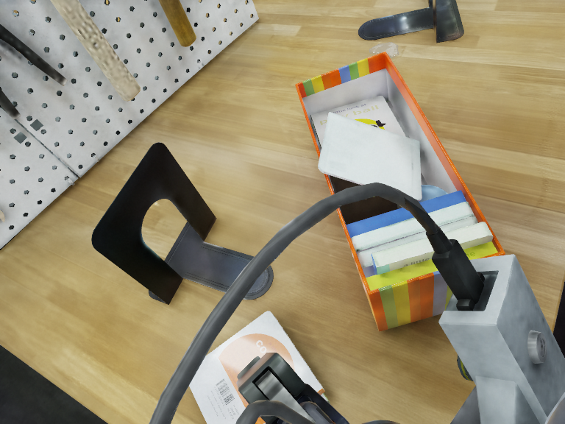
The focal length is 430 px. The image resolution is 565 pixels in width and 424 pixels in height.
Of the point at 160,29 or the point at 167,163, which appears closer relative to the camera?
the point at 167,163

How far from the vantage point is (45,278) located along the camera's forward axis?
55.7 cm

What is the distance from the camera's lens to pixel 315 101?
50.4 centimetres

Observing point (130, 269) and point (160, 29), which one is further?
point (160, 29)

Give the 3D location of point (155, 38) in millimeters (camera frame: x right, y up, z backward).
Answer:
(-189, 257, -632)

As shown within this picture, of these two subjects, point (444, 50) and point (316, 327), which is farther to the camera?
point (444, 50)

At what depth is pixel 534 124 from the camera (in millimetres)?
478

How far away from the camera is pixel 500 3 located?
59.9cm

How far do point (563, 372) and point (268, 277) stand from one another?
1.024 ft

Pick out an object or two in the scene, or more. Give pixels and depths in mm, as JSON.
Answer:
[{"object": "black bookend", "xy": [124, 219], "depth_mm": 389}, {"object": "brown wooden handle", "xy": [176, 11], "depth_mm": 596}, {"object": "white book", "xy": [378, 152], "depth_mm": 419}]

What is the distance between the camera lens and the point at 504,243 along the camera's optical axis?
1.361 ft

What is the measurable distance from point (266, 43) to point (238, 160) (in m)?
0.248

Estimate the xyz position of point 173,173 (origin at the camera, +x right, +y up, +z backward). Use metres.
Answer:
(-0.112, 0.040, -0.435)

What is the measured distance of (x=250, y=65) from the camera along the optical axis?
683 mm

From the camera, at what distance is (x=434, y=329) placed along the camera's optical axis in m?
0.390

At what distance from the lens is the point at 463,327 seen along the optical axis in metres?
0.157

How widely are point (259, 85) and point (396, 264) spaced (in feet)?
1.370

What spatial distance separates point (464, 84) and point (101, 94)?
497mm
